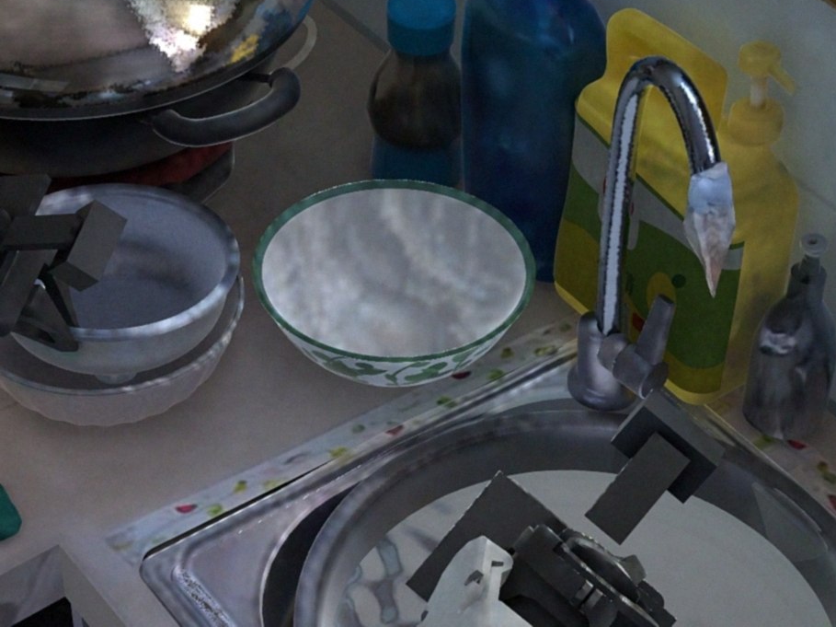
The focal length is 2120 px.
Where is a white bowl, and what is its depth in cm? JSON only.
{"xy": [387, 316], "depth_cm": 145.7}
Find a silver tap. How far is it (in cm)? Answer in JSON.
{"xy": [597, 371], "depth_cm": 139.7}
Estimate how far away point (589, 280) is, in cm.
143.8
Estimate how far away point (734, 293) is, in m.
1.34
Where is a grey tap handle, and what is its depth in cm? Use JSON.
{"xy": [647, 367], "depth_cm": 135.5}
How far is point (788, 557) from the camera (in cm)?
136.1
